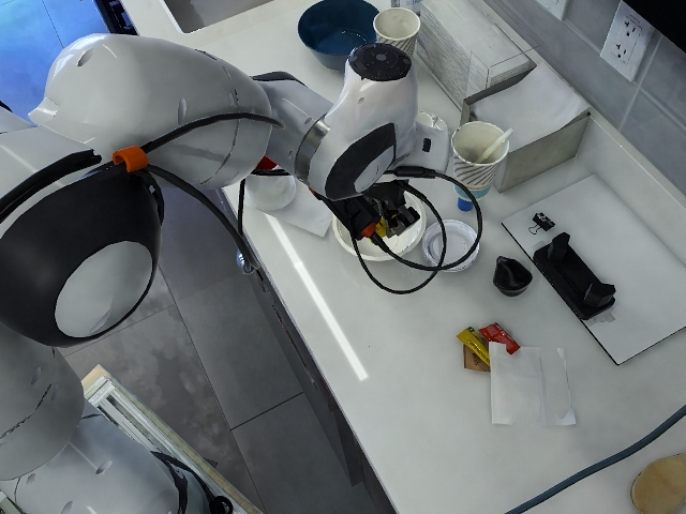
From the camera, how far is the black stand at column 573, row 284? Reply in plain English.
101.7 cm from the camera.
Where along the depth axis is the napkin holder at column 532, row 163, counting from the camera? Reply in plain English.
Maybe 110.3 cm.
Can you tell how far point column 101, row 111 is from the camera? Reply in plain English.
I'd say 40.6 cm.
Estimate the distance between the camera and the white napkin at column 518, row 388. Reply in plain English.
Its depth is about 95.1 cm.
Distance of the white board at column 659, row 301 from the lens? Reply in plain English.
The camera is 100.5 cm from the white board at column 659, row 301.
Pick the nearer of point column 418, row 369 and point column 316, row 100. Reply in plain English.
It looks like point column 316, row 100 is nearer.
